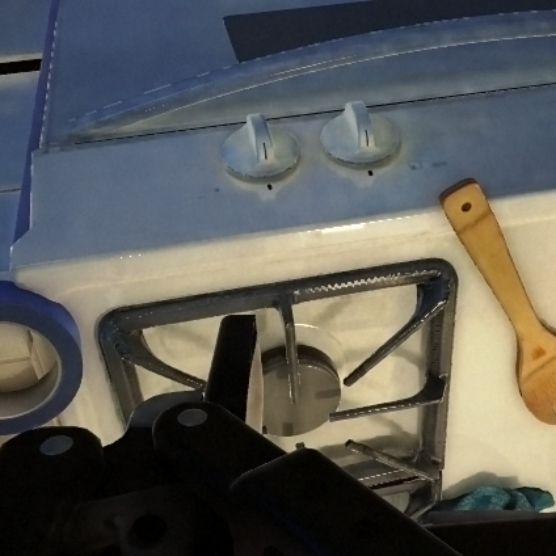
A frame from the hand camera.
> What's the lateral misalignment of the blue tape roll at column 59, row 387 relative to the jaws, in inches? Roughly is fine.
8 in to the left
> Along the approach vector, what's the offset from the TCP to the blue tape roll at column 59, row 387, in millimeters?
336 mm
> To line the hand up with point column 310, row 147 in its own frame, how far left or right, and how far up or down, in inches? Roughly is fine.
1 in to the left and 2 in down
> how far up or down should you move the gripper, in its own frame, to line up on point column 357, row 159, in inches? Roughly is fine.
2 in down
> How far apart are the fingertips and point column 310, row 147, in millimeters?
449 mm
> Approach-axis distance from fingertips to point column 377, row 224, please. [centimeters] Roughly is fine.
38 cm
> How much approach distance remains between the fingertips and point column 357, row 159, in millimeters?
418 mm
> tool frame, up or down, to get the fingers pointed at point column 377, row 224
down
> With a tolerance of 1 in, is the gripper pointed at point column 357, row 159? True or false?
false
